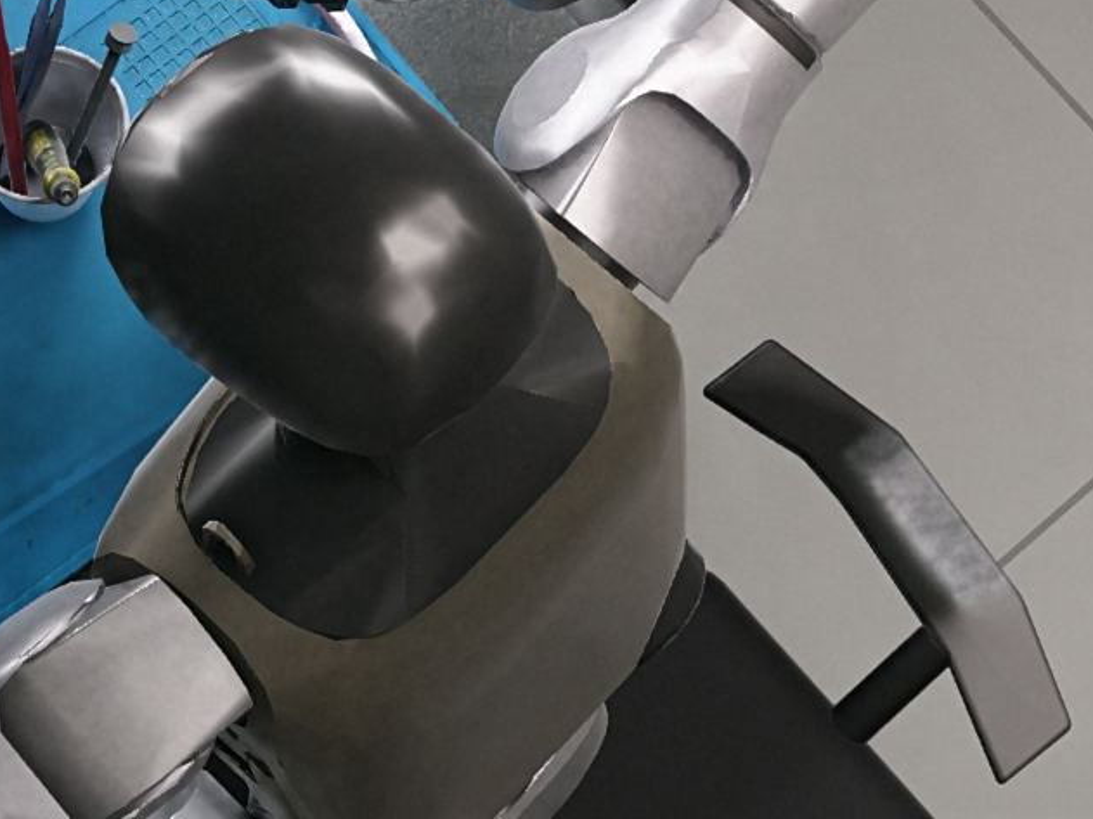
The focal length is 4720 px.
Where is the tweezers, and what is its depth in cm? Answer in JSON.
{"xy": [33, 70], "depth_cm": 196.0}
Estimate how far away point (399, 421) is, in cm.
146.2
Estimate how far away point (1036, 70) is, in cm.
286.6
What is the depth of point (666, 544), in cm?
177.8
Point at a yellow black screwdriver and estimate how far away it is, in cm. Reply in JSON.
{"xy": [44, 158], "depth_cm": 195.5}
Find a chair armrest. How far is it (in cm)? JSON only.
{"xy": [913, 530], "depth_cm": 228.6}
